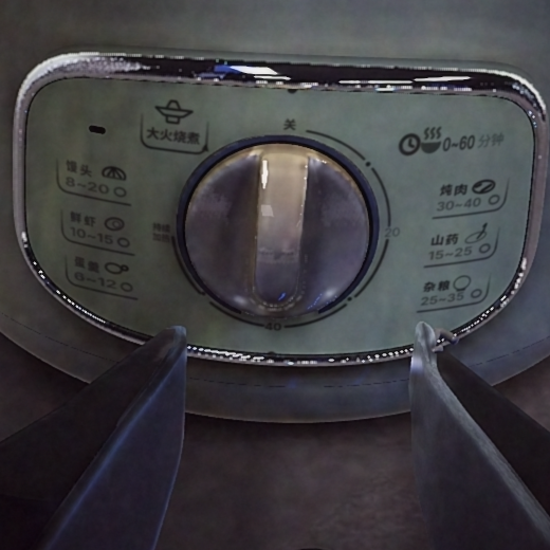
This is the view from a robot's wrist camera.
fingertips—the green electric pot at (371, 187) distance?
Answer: 5.0cm.
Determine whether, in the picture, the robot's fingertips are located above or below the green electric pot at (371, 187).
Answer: Below.
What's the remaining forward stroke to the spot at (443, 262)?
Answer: 5.0cm.
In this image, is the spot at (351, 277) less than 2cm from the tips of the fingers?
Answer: No.
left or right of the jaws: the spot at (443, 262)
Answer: Right.
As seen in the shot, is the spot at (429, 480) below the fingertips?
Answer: Yes.
